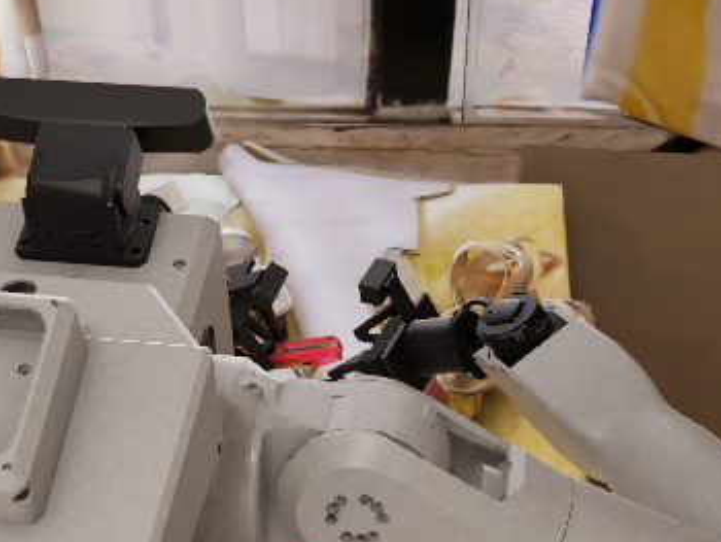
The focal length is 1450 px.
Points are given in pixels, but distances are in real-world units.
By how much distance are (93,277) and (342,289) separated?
86.9 cm

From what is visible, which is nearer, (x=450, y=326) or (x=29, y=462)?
(x=29, y=462)

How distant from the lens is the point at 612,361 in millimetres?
1307

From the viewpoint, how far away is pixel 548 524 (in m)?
1.020

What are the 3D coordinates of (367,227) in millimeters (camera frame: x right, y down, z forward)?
(10, -59, 1990)

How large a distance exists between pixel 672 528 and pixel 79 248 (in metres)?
0.474

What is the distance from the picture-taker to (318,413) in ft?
3.384

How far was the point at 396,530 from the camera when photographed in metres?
1.014

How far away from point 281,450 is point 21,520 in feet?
0.875

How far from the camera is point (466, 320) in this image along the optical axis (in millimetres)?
1435

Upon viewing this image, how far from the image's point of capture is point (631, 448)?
125.2 centimetres

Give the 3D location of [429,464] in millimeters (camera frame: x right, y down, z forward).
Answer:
(48, 134, 1004)

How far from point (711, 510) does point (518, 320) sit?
0.273 m

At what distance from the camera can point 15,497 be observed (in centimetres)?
77.9

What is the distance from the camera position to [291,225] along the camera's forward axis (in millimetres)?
1986

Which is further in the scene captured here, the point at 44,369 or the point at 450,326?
the point at 450,326

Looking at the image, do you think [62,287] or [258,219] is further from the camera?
[258,219]
